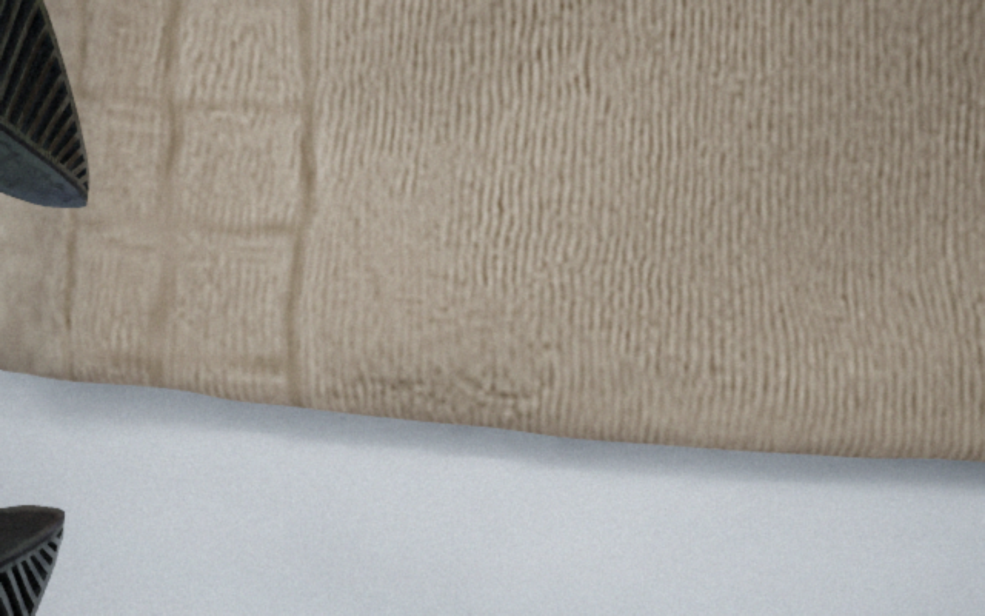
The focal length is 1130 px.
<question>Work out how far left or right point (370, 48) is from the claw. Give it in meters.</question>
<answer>right: 0.043 meters</answer>
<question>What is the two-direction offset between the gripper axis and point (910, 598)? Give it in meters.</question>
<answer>right: 0.158 meters, down: 0.050 meters</answer>
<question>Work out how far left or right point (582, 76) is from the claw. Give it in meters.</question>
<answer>right: 0.090 meters</answer>
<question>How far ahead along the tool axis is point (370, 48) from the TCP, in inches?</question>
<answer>2.2 inches</answer>
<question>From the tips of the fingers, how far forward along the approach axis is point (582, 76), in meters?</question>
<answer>0.053 meters</answer>
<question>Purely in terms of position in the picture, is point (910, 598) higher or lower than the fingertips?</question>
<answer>lower</answer>
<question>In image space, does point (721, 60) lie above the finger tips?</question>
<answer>yes</answer>
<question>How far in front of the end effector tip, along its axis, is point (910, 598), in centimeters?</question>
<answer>6.6 centimeters</answer>
